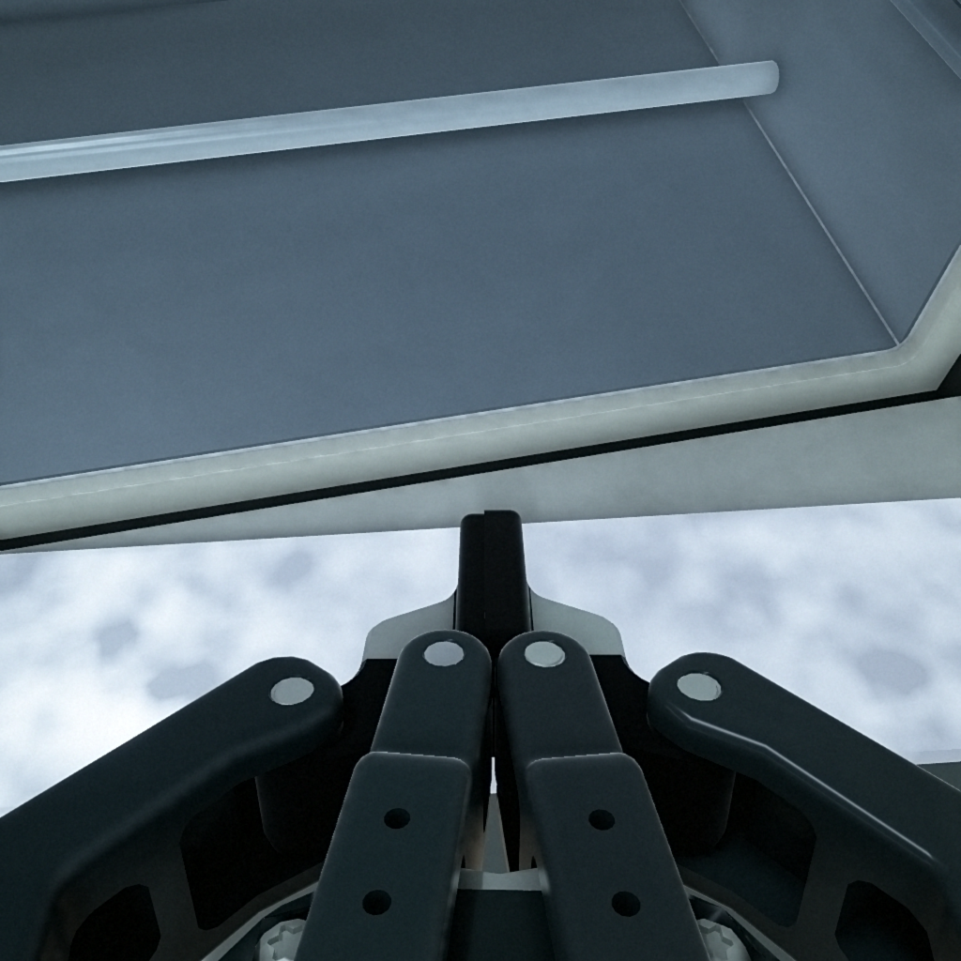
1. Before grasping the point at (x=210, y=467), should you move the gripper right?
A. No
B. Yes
A
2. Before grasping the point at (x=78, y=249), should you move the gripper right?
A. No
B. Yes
A
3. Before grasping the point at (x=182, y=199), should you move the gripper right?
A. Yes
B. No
B
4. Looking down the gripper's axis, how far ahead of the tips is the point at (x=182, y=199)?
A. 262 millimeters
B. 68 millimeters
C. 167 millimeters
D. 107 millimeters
D
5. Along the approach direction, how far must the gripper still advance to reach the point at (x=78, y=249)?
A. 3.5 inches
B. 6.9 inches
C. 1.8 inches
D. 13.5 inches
A
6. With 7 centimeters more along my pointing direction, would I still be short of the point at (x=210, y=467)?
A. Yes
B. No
B
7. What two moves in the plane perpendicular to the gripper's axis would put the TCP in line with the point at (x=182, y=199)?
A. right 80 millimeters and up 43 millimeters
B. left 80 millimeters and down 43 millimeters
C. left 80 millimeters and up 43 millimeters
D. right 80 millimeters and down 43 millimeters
C
